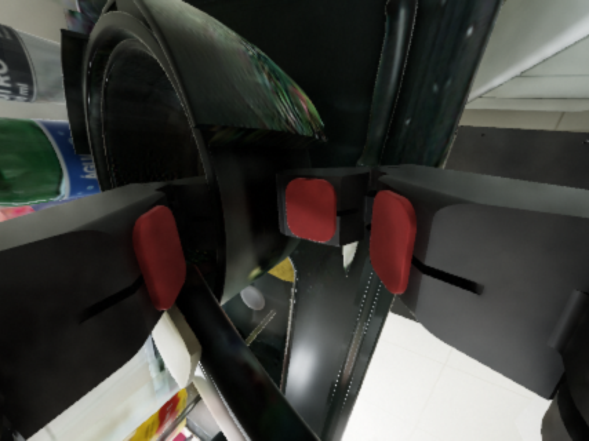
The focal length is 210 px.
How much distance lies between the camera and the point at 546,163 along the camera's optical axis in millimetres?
606

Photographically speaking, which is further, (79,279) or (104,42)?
(104,42)

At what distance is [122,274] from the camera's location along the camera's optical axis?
0.054 meters

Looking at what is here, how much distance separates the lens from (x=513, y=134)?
0.612m

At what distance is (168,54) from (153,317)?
0.301 ft

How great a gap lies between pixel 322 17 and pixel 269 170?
0.169m

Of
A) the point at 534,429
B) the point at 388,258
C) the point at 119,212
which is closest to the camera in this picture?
the point at 119,212

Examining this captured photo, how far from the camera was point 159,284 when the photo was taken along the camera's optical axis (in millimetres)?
66

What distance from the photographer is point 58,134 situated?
0.691 ft

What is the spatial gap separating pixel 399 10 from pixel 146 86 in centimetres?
21.0

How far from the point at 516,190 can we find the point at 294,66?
0.225 metres

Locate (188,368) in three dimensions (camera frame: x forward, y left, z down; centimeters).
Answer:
(8.6, 4.5, 6.2)

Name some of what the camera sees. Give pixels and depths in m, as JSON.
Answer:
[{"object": "black fryer pot", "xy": [242, 121], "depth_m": 0.090}, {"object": "black handle", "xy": [389, 95], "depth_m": 0.182}]

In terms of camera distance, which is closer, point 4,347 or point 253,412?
point 4,347

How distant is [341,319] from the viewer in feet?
0.954

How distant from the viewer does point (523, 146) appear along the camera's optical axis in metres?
0.612

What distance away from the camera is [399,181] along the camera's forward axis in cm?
7.8

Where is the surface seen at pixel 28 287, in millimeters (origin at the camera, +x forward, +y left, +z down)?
(39, 54, 14)
